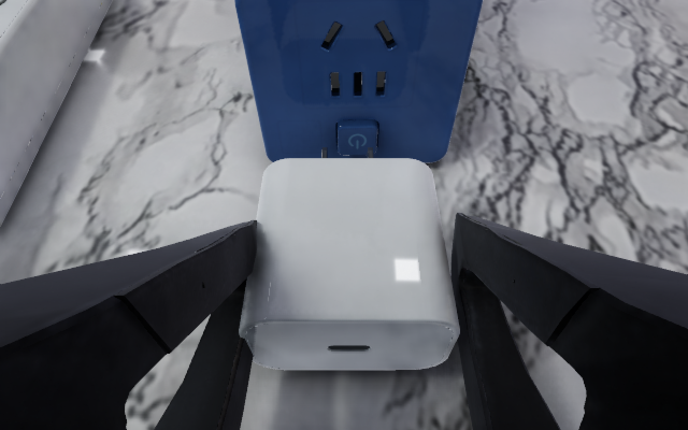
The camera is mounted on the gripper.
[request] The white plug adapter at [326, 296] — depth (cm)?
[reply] 8.2 cm.
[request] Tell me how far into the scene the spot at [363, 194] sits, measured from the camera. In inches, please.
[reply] 3.8 in.
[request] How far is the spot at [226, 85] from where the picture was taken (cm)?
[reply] 17.7 cm.
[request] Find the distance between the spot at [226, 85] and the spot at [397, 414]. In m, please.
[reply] 0.138 m.
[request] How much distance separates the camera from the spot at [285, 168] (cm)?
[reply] 10.2 cm.
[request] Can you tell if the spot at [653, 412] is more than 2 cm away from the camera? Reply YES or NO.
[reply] YES.
